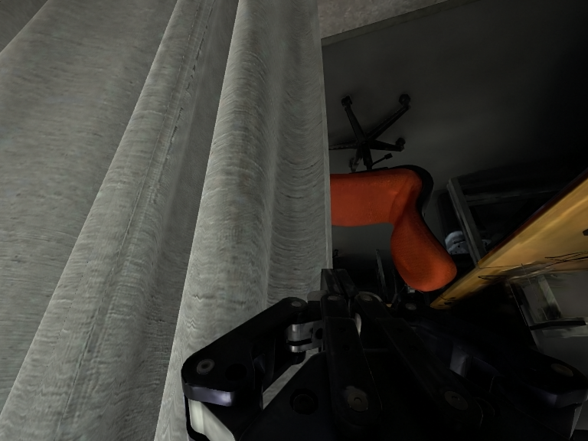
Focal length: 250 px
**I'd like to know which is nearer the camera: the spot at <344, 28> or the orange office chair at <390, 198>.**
spot at <344, 28>

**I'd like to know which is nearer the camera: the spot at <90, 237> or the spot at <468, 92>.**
spot at <90, 237>

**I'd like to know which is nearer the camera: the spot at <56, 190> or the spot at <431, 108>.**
spot at <56, 190>

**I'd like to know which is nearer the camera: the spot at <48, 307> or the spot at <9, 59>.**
spot at <48, 307>

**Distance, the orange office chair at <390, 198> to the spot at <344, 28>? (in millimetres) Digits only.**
843

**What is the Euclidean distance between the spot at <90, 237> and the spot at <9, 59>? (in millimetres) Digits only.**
468

